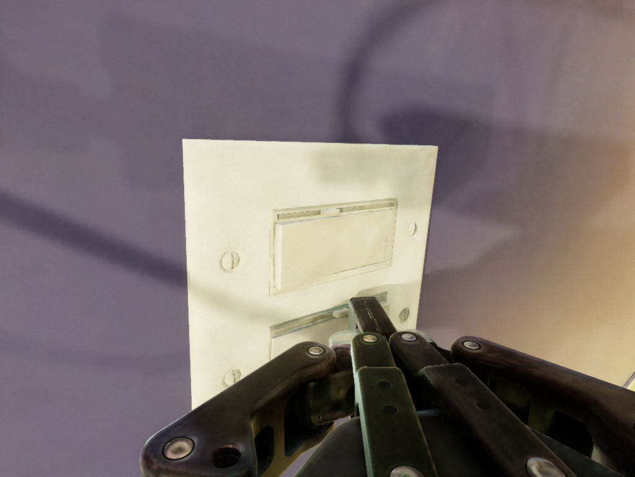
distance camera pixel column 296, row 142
139 millimetres

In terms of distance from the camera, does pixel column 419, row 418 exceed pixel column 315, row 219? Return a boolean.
False

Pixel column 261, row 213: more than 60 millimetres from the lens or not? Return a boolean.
True

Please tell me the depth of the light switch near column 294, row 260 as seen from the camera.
144 millimetres

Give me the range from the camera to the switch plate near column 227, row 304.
135 millimetres

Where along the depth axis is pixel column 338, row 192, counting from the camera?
155 millimetres

